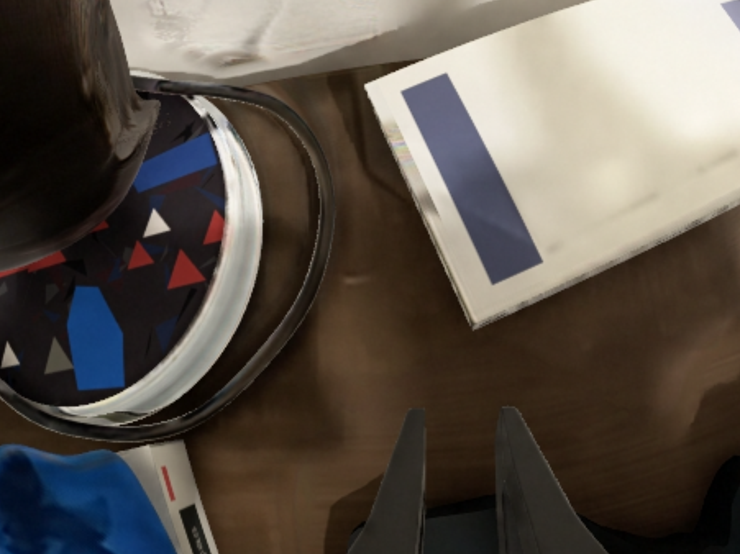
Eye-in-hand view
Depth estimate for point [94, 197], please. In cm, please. 13.9 centimetres.
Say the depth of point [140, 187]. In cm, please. 19.1 centimetres.
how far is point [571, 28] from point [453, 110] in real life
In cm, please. 5.7 centimetres.
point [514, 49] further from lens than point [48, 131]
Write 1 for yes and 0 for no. 1
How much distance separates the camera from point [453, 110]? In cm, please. 17.9 centimetres.
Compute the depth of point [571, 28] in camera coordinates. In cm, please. 17.7 centimetres.
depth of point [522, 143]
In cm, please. 17.3 centimetres.
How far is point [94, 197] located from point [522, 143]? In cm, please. 13.5 centimetres.
